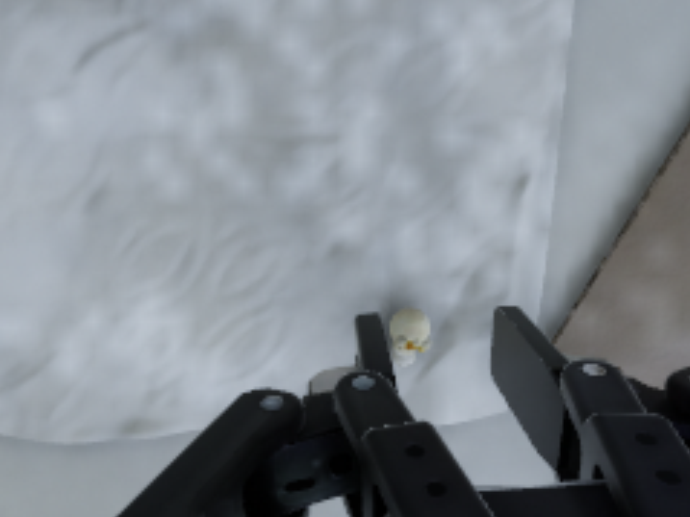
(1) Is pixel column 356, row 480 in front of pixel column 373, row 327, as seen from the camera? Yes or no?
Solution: yes
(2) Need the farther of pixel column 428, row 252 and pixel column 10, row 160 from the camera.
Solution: pixel column 428, row 252
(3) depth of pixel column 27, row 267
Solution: around 0.165 meters
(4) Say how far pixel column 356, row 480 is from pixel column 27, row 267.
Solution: around 0.111 meters
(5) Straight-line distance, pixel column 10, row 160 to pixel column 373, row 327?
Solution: around 0.103 meters
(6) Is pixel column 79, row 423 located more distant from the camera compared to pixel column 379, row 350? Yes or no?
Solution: yes
